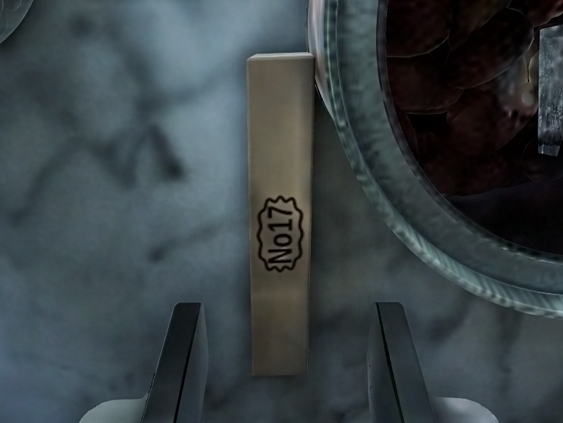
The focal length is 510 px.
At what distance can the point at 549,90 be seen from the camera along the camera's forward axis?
9.9 cm

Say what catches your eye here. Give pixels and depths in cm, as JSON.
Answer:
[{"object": "wooden block", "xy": [288, 328], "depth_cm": 12.2}]

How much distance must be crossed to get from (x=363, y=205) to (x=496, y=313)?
5.3cm

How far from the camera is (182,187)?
0.14 meters

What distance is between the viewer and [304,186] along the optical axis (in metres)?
0.11

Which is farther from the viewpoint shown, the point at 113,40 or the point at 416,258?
the point at 416,258

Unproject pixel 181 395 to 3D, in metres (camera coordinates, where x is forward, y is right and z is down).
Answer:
(0.099, -0.019, 0.035)

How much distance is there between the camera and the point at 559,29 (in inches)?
3.81

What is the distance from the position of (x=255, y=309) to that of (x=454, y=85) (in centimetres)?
6.7

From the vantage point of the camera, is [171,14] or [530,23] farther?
[171,14]

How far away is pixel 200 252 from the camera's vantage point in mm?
143

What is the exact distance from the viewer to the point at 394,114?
71mm

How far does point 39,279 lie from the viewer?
14.6 cm

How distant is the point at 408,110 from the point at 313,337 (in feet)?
0.24

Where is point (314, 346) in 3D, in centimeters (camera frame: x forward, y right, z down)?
(15.4, 1.0, 4.1)

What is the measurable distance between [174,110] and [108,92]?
1.7 centimetres

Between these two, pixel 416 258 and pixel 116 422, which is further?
pixel 416 258

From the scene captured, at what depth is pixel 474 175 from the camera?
0.12 m
